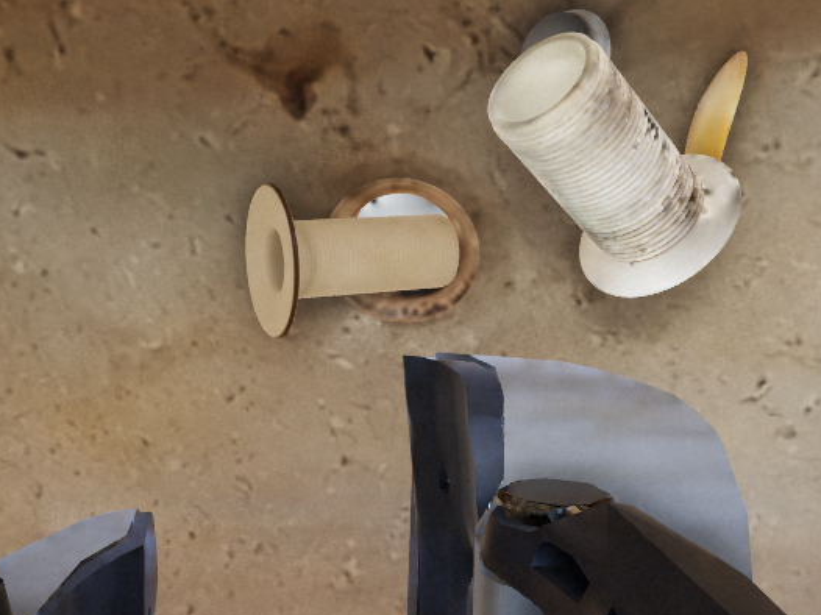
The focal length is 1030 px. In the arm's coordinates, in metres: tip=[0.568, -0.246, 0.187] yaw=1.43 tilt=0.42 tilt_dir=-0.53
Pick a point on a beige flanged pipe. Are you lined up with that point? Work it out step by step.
Beige flanged pipe: at (359, 244)
Going straight down, the gripper lands at: (445, 57)
Offset right in the picture ≈ -0.026 m
Offset up in the picture ≈ -0.064 m
Picture right, in the arm's axes = (cos(yaw), sin(yaw)) = (cos(1.43), sin(1.43)) = (0.140, 0.990)
Picture up, in the arm's axes = (-sin(yaw), cos(yaw)) = (-0.990, 0.140)
Move = offset right · picture right + offset up · picture up = -0.026 · (0.140, 0.990) + (-0.064) · (-0.990, 0.140) = (0.060, -0.035) m
New position = tip + move = (0.568, -0.246) + (0.060, -0.035) = (0.628, -0.281) m
Length of the move = √(0.060² + (-0.035)²) = 0.069 m
Lined up (within 0.02 m)? 0.069 ≥ 0.02, so no
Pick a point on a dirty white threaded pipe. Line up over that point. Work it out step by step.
Dirty white threaded pipe: at (575, 131)
Going straight down, the gripper lands at: (445, 57)
Offset right in the picture ≈ 0.042 m
Offset up in the picture ≈ -0.004 m
Picture right, in the arm's axes = (cos(yaw), sin(yaw)) = (cos(1.43), sin(1.43)) = (0.140, 0.990)
Picture up, in the arm's axes = (-sin(yaw), cos(yaw)) = (-0.990, 0.140)
Move = offset right · picture right + offset up · picture up = 0.042 · (0.140, 0.990) + (-0.004) · (-0.990, 0.140) = (0.010, 0.041) m
New position = tip + move = (0.568, -0.246) + (0.010, 0.041) = (0.578, -0.205) m
Length of the move = √(0.010² + 0.041²) = 0.042 m
Lined up already (within 0.02 m)? 0.042 ≥ 0.02, so no
